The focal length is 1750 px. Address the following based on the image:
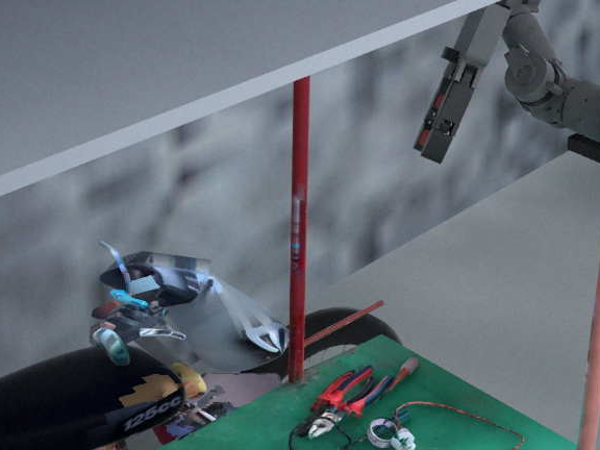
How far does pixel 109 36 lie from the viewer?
1834mm

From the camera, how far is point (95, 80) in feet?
5.701

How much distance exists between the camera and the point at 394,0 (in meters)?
1.900

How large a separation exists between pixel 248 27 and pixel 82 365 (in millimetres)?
1506

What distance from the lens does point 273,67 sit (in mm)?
1754

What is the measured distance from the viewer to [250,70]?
5.738 feet

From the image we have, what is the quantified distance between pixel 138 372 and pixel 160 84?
1.562m

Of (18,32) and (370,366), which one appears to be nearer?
(18,32)

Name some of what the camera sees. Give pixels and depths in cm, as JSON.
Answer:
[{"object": "white tape roll", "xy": [371, 433], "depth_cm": 296.1}]

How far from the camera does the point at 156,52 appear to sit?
1.795 m

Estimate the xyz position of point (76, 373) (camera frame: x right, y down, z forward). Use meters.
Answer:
(-0.411, 0.273, 3.207)

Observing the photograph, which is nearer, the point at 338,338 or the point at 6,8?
the point at 6,8

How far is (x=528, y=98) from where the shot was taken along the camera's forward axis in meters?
3.089

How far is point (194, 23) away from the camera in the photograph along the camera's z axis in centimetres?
186.0

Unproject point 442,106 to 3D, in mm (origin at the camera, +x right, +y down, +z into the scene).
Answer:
(250, -208, 3074)

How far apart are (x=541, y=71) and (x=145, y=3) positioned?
130.6 centimetres

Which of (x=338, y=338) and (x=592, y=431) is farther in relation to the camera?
(x=338, y=338)

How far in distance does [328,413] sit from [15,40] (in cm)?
134.7
